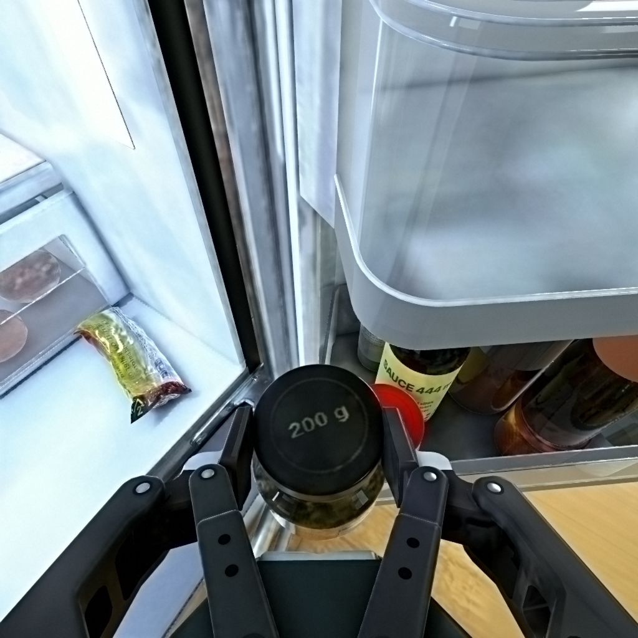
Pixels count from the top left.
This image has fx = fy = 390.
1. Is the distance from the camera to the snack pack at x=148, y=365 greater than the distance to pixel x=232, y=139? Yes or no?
Yes.
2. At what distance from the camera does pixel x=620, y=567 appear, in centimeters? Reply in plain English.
Relative to the camera, pixel x=620, y=567 sits at a depth of 111.0 centimeters.
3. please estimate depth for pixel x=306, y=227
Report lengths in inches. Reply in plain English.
From where the picture was taken, pixel x=306, y=227 is about 8.3 inches away.
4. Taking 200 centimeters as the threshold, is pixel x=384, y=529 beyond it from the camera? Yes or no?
No.
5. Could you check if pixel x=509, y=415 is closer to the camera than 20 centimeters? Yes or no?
No.
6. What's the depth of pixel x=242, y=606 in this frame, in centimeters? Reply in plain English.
Along the camera's viewing axis, pixel x=242, y=606 is 8.3 centimeters out.
